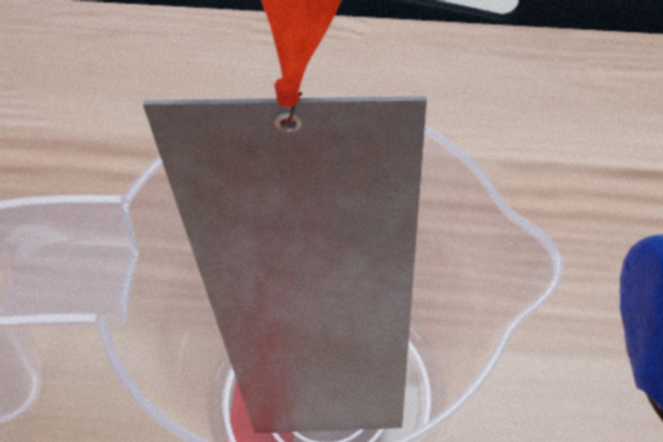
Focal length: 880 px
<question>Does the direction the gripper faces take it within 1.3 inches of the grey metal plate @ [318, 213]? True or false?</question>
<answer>true</answer>
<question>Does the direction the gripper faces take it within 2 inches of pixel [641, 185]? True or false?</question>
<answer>false</answer>
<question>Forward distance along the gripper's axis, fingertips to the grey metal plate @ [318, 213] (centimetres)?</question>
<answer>About 3.9 centimetres, forward only.</answer>
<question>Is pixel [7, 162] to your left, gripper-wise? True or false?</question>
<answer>true</answer>
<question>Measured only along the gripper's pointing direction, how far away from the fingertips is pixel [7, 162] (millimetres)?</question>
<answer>Roughly 181 millimetres ahead of the tips.</answer>
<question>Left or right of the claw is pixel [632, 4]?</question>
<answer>Should be right.</answer>
